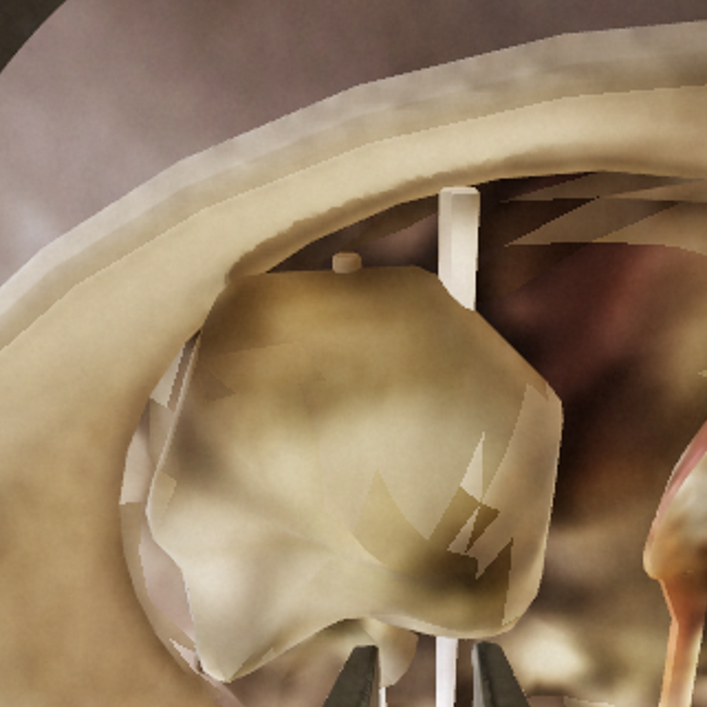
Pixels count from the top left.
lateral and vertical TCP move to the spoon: Right: 49 millimetres and up: 39 millimetres.
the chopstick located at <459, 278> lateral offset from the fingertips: Right: 5 millimetres.
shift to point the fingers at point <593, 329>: Right: 27 millimetres and up: 66 millimetres.
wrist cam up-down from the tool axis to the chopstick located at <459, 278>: Up: 75 millimetres.
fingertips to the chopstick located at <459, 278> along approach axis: 6 millimetres.
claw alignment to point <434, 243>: Right: 1 millimetre and up: 79 millimetres.
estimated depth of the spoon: 88 millimetres.
